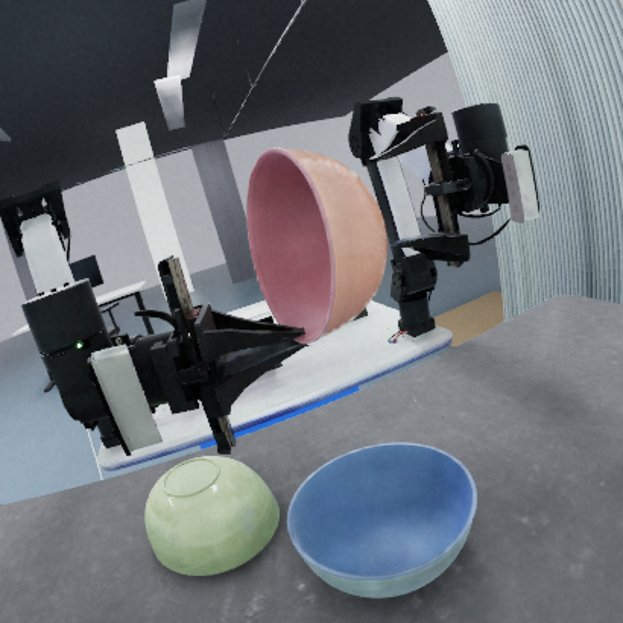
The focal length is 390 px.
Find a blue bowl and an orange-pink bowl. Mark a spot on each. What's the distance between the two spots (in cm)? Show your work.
Blue bowl: at (409, 496), depth ≈ 31.2 cm
Orange-pink bowl: at (339, 218), depth ≈ 21.8 cm
Gap in the image plane ≈ 24.2 cm
Depth gap = 31.2 - 21.8 = 9.4 cm
Distance = √(gap in the image plane² + depth gap²) = √(24.2² + 9.4²) = 26.0 cm
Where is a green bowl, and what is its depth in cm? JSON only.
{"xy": [228, 520], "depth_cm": 31.6}
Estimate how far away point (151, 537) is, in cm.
33.0
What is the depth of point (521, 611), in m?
0.173
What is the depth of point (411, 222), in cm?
64.1
